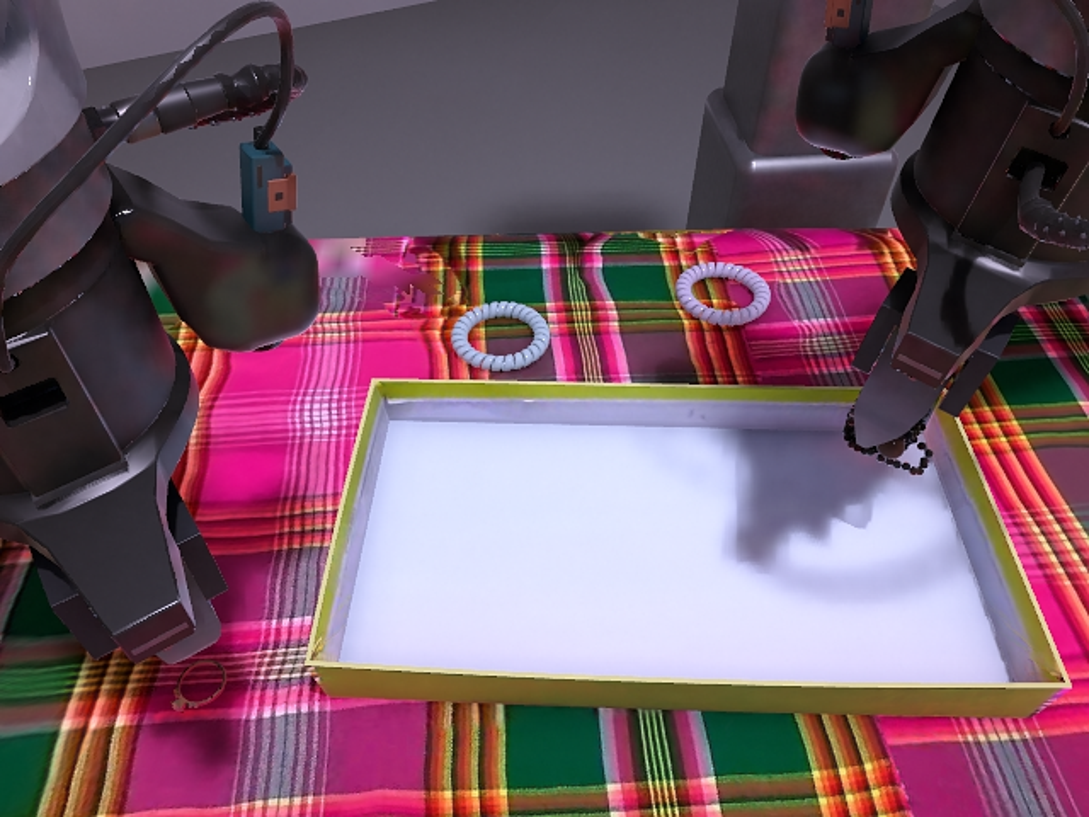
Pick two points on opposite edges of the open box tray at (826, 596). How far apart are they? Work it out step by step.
Actual size ≈ 30.0 cm
Opposite edges: (332, 540), (1017, 554)
Size in pixels = √((1017 − 332)² + (554 − 540)²) = 685 px
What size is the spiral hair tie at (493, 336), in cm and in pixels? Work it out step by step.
Actual size ≈ 5.6 cm
Opposite edges: (451, 336), (549, 336)
Size in pixels = 549 − 451 = 98 px
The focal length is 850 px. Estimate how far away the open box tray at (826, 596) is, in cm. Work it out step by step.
Depth = focal length × actual size ÷ size in pixels = 850 × 30.0 ÷ 685 = 37.2 cm
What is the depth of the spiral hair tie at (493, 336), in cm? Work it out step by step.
Depth = focal length × actual size ÷ size in pixels = 850 × 5.6 ÷ 98 = 48.6 cm
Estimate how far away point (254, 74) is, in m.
0.205
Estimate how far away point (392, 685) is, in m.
0.331
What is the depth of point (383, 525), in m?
0.400
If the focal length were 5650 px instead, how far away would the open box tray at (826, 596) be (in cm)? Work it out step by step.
Depth = focal length × actual size ÷ size in pixels = 5650 × 30.0 ÷ 685 = 247.4 cm
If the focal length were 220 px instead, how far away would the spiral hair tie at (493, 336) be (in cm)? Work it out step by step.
Depth = focal length × actual size ÷ size in pixels = 220 × 5.6 ÷ 98 = 12.6 cm
